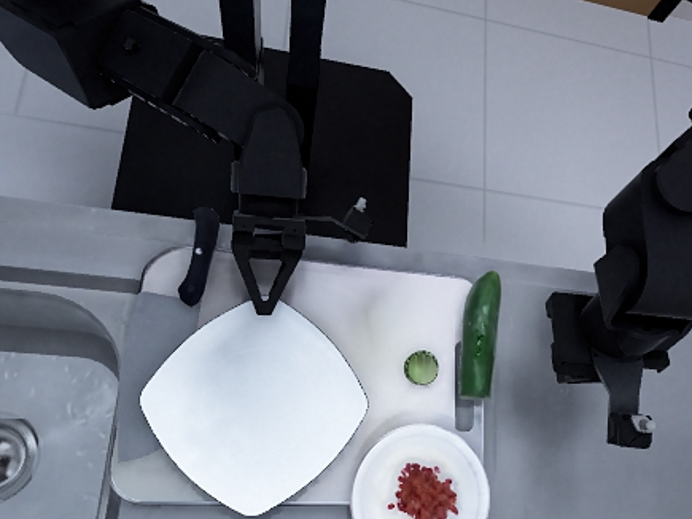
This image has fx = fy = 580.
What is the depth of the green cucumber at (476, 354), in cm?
69.6
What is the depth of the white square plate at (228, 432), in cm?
55.1
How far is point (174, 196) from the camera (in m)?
1.205
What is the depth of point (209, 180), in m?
1.233
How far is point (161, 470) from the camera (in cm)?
57.9
